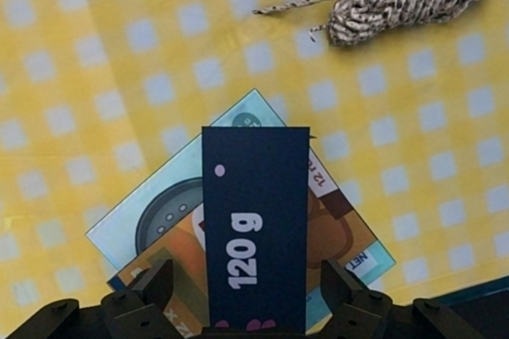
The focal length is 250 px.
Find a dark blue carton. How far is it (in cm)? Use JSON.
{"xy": [258, 248], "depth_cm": 11.7}
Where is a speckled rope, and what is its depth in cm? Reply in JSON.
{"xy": [351, 13], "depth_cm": 21.6}
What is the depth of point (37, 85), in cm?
25.3
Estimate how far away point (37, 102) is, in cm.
25.5
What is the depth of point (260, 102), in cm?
16.7
